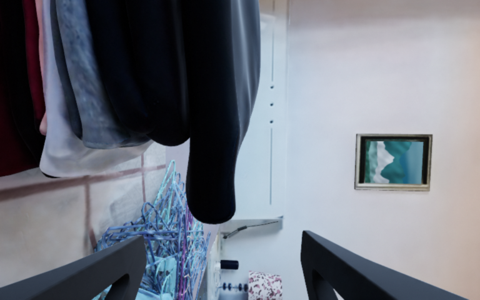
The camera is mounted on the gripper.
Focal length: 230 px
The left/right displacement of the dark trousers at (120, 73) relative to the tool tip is 5.8 cm to the left.
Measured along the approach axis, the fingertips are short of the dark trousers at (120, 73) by 5.1 cm.
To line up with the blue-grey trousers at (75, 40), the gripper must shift left.
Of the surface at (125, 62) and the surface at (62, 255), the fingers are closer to the surface at (125, 62).
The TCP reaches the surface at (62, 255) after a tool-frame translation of 21.1 cm to the left, 13.6 cm down and 16.1 cm forward.
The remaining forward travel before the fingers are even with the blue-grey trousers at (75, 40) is 5.4 cm.
